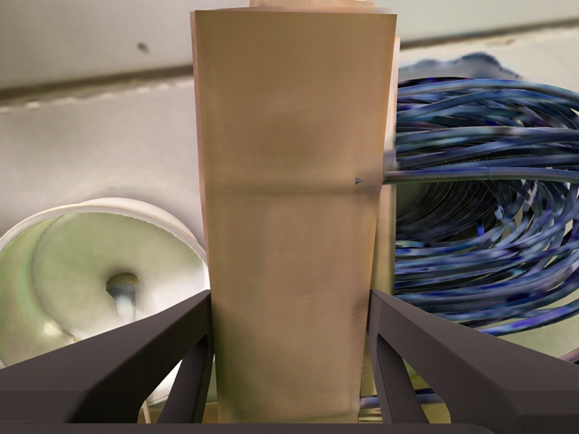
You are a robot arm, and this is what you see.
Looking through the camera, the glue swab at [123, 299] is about 21.4 centimeters away.
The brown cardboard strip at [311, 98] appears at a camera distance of 10.1 centimeters.
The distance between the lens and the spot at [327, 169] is 10.7 centimeters.
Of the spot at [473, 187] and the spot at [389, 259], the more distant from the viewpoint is the spot at [473, 187].
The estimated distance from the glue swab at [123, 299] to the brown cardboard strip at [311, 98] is 15.9 centimeters.
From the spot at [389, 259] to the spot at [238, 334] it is 6.7 centimeters.
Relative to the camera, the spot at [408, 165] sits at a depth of 14.8 centimeters.
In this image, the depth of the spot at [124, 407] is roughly 6.5 centimeters.
